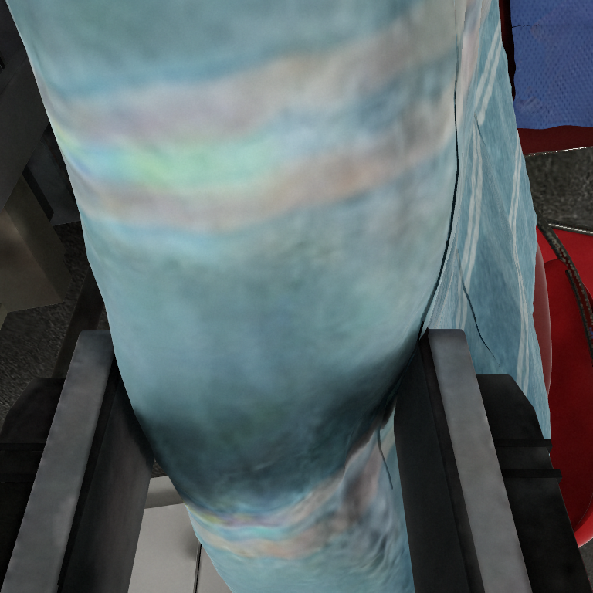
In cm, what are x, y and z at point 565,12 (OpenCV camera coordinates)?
(20.9, -22.1, 53.8)

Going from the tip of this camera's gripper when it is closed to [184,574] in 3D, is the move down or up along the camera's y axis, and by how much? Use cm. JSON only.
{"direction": "down", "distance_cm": 58.7}

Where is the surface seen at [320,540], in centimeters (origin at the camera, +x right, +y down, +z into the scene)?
(0.3, 3.3, 9.2)

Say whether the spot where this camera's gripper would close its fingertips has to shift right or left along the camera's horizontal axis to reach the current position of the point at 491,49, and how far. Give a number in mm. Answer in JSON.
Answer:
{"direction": "right", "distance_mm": 86}

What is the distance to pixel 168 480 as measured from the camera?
5.734 feet

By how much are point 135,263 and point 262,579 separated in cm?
6.0

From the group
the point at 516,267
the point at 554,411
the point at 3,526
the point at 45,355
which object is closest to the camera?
the point at 3,526

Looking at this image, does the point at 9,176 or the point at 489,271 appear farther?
the point at 9,176

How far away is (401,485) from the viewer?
9.1 cm

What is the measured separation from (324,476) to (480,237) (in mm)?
157

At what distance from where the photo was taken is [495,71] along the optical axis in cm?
30.2

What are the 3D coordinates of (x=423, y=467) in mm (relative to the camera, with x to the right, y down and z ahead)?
(14, 19, 78)

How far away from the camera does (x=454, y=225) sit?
0.228 feet

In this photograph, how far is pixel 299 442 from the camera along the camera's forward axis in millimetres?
77

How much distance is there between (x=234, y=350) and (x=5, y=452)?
0.097 ft

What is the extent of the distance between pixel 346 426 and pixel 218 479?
16mm

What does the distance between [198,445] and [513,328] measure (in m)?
0.18

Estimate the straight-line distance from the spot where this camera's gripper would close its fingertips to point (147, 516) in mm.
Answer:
1642

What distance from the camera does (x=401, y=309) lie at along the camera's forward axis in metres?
0.07

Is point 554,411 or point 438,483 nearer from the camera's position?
point 438,483

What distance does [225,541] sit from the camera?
93 mm

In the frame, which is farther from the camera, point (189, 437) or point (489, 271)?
point (489, 271)

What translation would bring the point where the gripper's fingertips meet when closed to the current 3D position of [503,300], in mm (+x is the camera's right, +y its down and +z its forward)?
(73, -9, 143)

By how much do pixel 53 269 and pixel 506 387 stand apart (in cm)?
96.7

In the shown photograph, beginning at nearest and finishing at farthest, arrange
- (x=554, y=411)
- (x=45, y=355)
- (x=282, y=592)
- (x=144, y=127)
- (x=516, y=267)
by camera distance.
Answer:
(x=144, y=127)
(x=282, y=592)
(x=516, y=267)
(x=554, y=411)
(x=45, y=355)

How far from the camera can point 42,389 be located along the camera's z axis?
0.08 m

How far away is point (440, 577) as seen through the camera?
70 mm
